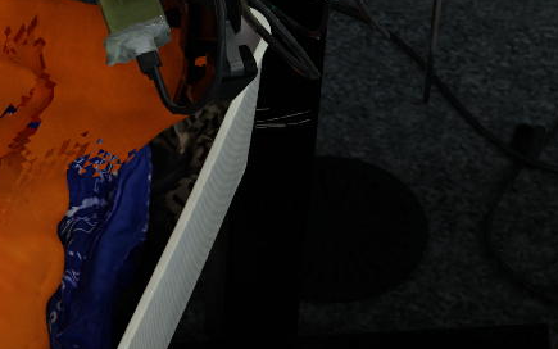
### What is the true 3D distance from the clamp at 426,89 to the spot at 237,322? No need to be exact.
0.5 meters

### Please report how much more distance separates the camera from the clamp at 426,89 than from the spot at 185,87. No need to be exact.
0.5 meters

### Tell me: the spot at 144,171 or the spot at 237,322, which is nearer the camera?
the spot at 144,171

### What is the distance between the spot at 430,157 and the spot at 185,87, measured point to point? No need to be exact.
1.2 meters

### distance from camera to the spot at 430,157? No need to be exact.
2.7 meters

